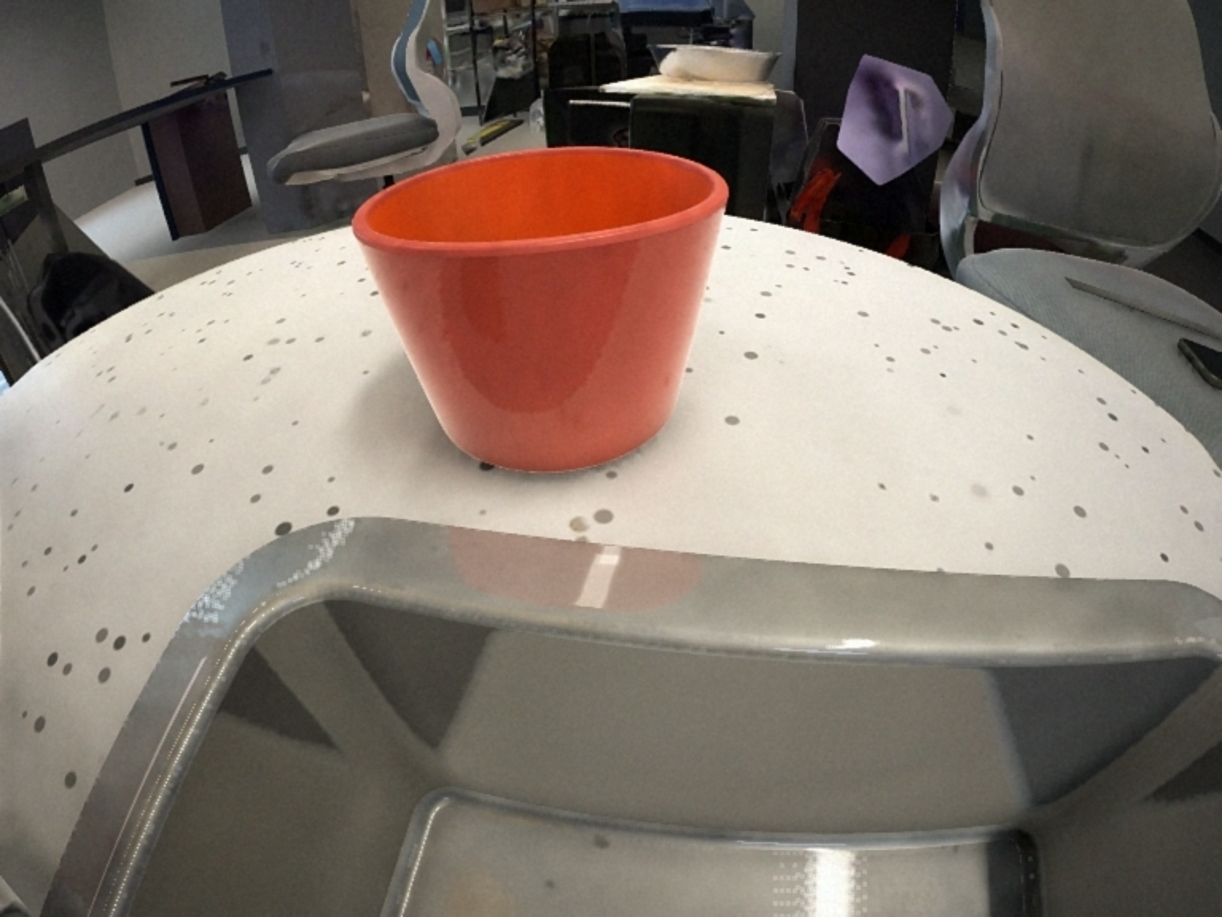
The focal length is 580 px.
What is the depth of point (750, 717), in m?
0.076
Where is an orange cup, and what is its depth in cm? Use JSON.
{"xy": [474, 279], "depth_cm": 6.5}
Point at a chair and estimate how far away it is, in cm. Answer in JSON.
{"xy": [309, 161], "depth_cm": 113.8}
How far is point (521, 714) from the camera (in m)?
0.085
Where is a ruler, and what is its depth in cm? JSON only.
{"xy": [1197, 325], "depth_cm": 38.9}
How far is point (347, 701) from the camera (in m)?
0.086
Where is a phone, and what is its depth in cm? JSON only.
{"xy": [1213, 374], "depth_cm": 30.0}
